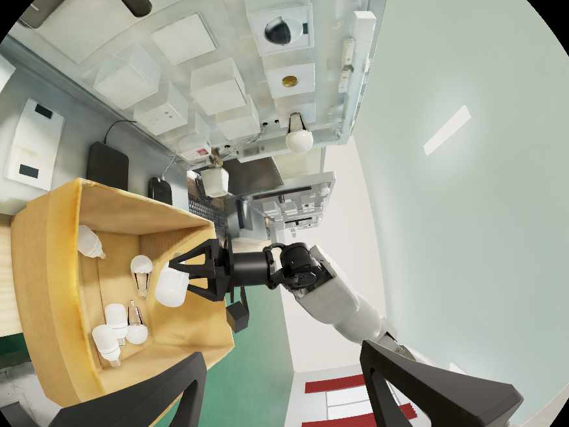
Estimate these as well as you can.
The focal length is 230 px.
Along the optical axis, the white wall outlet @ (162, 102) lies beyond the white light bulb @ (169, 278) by 6.2 cm.
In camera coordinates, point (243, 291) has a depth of 32.3 cm.
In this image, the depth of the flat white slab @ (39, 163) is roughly 21.4 cm.
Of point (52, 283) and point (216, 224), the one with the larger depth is point (216, 224).
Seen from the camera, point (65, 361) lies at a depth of 13.5 cm.
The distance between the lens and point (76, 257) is 15.6 cm.
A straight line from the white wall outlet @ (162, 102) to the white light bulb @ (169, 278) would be 31.7 cm long.
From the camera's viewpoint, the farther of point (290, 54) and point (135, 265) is point (135, 265).
